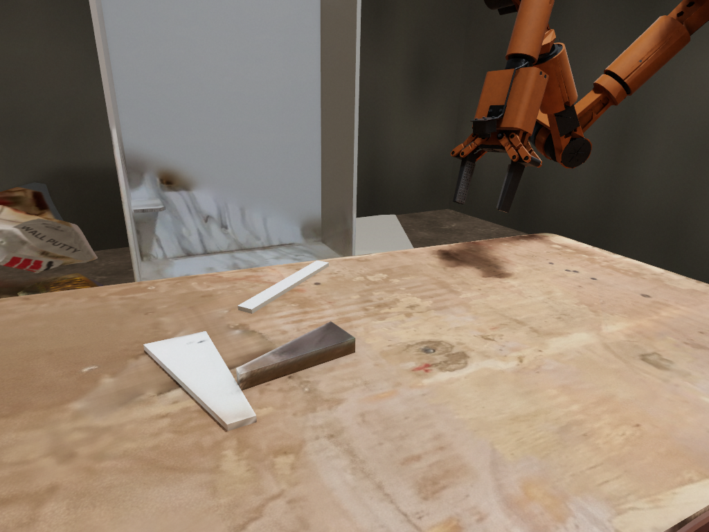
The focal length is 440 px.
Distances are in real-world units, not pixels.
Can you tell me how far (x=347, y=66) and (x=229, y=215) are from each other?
33.62 inches

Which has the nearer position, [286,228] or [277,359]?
[277,359]

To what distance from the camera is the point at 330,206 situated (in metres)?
2.145

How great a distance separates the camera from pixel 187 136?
190.1 cm

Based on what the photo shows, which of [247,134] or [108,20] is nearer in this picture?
[108,20]

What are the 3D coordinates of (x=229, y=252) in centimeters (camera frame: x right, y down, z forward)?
(-60.4, -6.5, 213.1)

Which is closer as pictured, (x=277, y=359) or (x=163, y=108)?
(x=277, y=359)

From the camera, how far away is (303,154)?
7.018ft

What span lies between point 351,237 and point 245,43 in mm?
943

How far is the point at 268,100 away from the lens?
1.989 m

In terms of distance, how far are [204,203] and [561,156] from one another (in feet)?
5.333

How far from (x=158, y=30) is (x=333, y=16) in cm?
70.3

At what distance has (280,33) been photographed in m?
1.922

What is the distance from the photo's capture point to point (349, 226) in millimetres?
1969

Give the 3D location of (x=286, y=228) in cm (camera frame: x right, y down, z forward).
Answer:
(-34.1, -18.7, 222.7)

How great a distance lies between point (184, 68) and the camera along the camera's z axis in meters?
1.813

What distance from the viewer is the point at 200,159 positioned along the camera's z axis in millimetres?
1952
